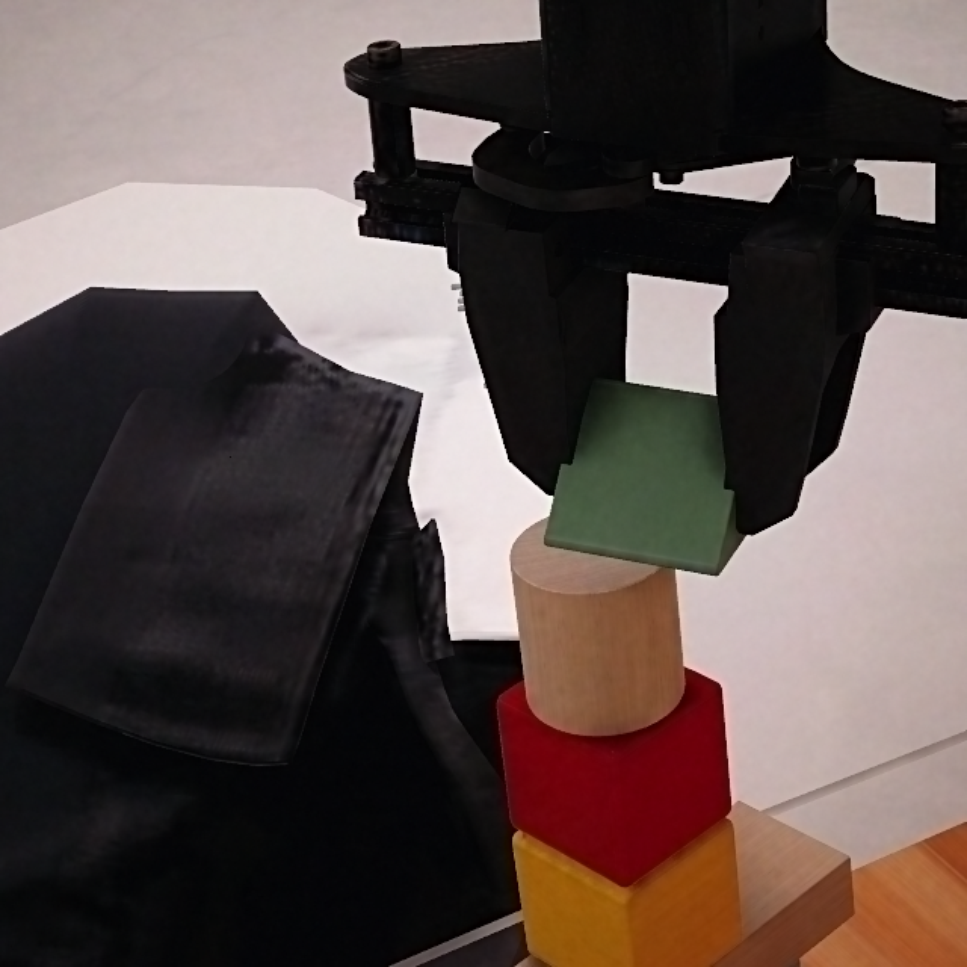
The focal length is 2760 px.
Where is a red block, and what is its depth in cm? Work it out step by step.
Pixel: (596, 812)
Endpoints: (506, 789), (729, 771)
Apparent size = √((729 − 506)² + (789 − 771)²) = 224 px
Real size ≈ 4.0 cm
Distance = focal length × real size / apparent size = 2760 × 4.0 / 224 = 49.3 cm
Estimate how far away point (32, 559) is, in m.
0.842
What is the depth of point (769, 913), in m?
0.524
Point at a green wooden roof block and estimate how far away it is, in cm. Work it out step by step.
Pixel: (624, 509)
Endpoints: (640, 563), (671, 388)
Apparent size = √((671 − 640)² + (563 − 388)²) = 178 px
Real size ≈ 2.8 cm
Distance = focal length × real size / apparent size = 2760 × 2.8 / 178 = 43.4 cm
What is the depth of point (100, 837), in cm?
71.4
